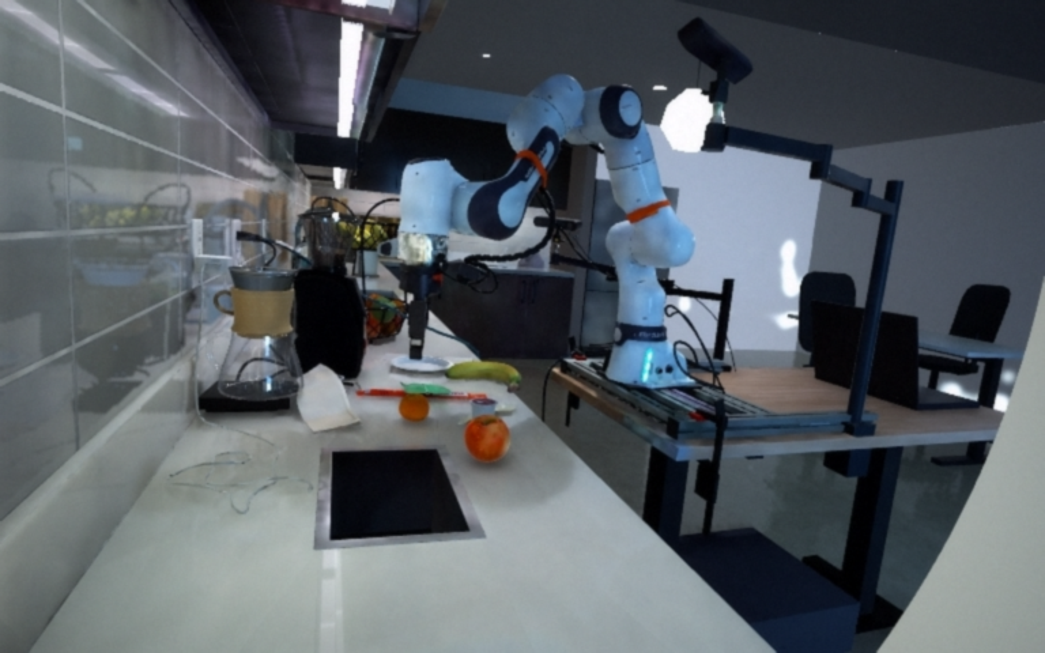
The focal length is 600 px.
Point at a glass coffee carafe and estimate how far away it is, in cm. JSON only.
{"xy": [248, 373], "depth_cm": 99.2}
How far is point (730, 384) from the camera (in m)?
1.707
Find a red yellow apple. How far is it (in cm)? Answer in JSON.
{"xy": [490, 433], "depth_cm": 86.7}
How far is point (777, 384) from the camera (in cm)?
175.7
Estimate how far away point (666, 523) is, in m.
1.550
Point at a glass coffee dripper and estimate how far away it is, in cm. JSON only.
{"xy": [271, 310], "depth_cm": 100.3}
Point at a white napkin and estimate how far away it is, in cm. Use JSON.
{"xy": [314, 403], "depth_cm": 104.1}
